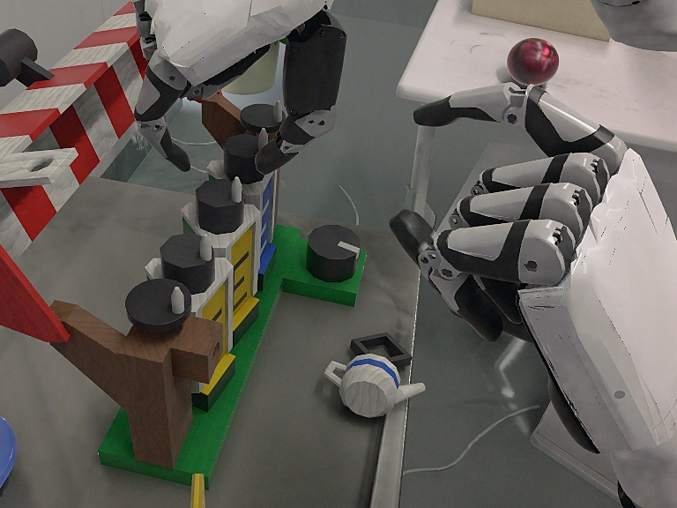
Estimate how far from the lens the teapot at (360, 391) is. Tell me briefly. It's 17.4 inches away.
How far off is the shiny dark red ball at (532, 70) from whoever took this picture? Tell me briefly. The shiny dark red ball at (532, 70) sits about 37.0 inches away.
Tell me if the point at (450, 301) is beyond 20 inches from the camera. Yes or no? No
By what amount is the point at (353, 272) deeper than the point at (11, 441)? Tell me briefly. Around 6.2 inches, I think.
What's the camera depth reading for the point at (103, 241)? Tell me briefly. Roughly 22.3 inches.
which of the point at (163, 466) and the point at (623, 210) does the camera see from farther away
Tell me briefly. The point at (163, 466) is deeper.
